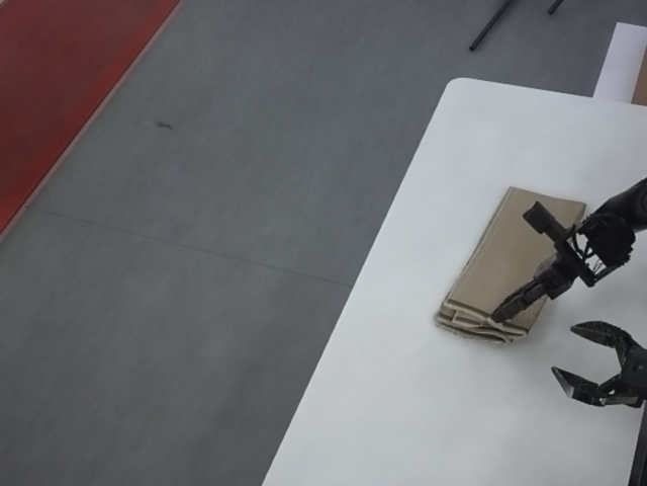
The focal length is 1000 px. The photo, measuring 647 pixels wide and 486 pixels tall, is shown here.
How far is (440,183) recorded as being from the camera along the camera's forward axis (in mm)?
2197

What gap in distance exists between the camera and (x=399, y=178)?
334.0 centimetres

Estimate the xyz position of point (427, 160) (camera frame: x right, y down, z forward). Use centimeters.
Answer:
(23.3, -18.5, 225.0)

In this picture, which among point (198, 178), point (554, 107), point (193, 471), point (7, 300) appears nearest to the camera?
point (554, 107)

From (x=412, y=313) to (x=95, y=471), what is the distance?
121.0 centimetres

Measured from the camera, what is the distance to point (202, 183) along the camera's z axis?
3.440 m

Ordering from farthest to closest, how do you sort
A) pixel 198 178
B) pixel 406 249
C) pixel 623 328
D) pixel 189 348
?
pixel 198 178 > pixel 189 348 > pixel 406 249 > pixel 623 328

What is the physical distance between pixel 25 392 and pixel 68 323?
0.851ft

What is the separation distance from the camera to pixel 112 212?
340.1 cm

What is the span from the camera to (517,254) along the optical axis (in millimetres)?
2013

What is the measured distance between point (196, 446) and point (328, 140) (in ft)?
4.083

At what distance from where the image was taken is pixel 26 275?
3253mm

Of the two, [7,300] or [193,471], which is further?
[7,300]

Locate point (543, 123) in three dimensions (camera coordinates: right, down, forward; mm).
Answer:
(503, -274, 2291)

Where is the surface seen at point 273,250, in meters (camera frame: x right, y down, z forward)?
(-0.160, 0.024, 3.195)

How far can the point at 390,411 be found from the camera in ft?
5.990

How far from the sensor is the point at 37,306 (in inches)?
124.42

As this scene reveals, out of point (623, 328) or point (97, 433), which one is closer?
point (623, 328)

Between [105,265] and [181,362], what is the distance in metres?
0.498

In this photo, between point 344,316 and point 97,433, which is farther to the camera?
point 97,433

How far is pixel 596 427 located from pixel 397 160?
5.784 ft

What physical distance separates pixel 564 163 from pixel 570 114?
0.161 meters

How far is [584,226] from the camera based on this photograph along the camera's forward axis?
1.740 meters
